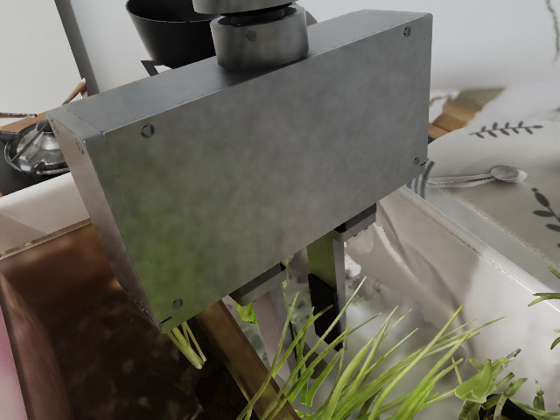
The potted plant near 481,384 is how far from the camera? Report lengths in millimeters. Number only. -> 121
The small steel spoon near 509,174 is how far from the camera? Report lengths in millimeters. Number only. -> 422
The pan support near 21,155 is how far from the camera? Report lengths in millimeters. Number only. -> 514
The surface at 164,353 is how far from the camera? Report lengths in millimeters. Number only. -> 300
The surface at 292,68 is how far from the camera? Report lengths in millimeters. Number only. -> 171
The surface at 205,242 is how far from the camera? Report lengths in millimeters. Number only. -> 174
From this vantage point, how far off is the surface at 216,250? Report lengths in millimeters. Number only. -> 179
